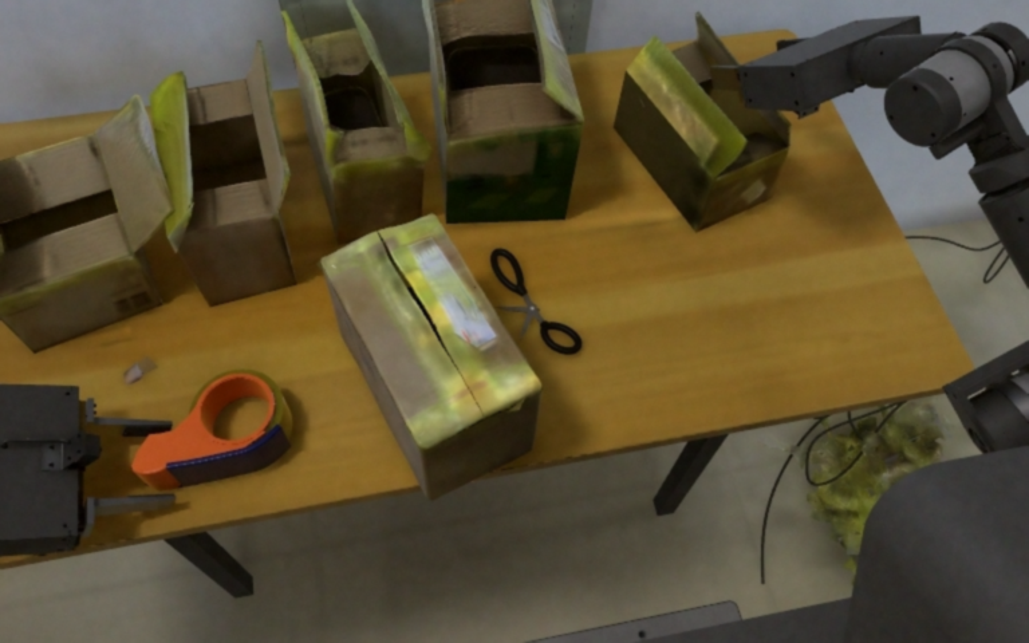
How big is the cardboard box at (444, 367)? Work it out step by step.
Real size ≈ 27.6 cm
Edges: (373, 231), (498, 468)
Size in the image = √((498 - 373)² + (468 - 231)²) = 268 px
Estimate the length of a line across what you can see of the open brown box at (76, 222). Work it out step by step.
Real size ≈ 21.5 cm
Edges: (47, 146), (114, 322)
Size in the image = √((114 - 47)² + (322 - 146)²) = 188 px
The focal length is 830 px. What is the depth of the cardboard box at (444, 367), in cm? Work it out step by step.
Distance = focal length · real size / size in the image = 830 · 27.6 / 268 = 85.5 cm
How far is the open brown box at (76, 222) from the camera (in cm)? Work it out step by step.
Distance = focal length · real size / size in the image = 830 · 21.5 / 188 = 94.9 cm
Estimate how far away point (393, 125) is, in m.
1.04
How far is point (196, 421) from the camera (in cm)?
84.8
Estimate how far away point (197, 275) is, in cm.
92.4
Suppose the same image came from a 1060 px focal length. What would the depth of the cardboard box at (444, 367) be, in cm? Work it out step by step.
Distance = focal length · real size / size in the image = 1060 · 27.6 / 268 = 109.2 cm
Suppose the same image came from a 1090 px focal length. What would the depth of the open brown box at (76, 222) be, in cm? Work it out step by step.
Distance = focal length · real size / size in the image = 1090 · 21.5 / 188 = 124.7 cm
